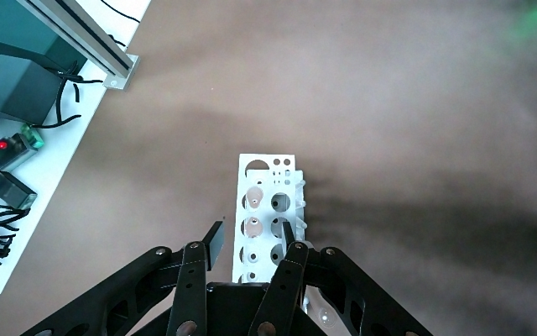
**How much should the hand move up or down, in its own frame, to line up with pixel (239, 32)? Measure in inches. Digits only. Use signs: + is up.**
13.2

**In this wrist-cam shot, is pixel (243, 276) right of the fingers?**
No.

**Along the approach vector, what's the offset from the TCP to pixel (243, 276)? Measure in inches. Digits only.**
3.7

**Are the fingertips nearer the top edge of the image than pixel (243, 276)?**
Yes.

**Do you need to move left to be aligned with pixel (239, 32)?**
Yes.

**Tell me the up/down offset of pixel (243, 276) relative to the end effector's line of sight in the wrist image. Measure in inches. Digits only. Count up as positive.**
-5.0

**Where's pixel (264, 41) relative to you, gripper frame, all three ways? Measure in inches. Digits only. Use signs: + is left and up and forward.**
-0.3, 12.3, 10.1

